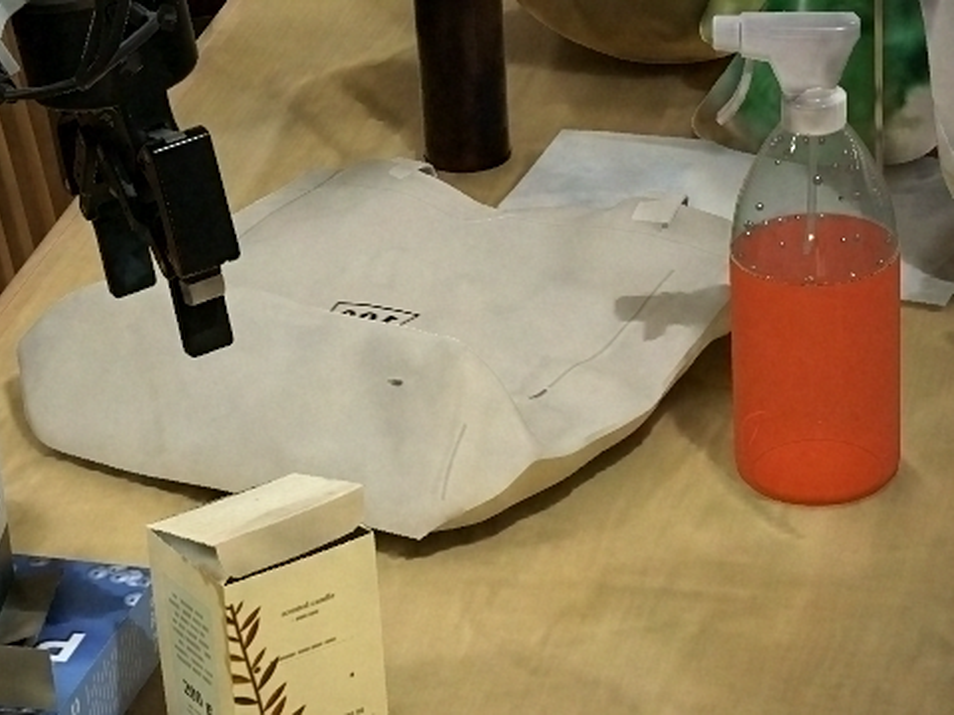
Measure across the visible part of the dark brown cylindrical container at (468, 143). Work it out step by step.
True span ≈ 5.4 cm
Edge pixels: (419, 88), (506, 82)
Apparent span = √((506 − 419)² + (88 − 82)²) = 87 px
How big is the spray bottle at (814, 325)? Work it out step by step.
True span ≈ 19.4 cm
Edge pixels: (814, 135), (814, 506)
Apparent span = 506 − 135 = 371 px
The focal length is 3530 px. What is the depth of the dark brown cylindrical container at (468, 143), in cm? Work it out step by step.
Depth = focal length × true span / apparent span = 3530 × 5.4 / 87 = 219.1 cm
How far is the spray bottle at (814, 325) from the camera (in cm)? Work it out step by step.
Depth = focal length × true span / apparent span = 3530 × 19.4 / 371 = 184.6 cm
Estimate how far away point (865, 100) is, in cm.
213.7
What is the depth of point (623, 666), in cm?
166.7
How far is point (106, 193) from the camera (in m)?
1.58
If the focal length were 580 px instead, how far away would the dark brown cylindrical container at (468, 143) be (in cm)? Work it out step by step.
Depth = focal length × true span / apparent span = 580 × 5.4 / 87 = 36.0 cm
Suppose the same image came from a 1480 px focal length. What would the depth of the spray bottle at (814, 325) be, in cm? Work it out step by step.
Depth = focal length × true span / apparent span = 1480 × 19.4 / 371 = 77.4 cm
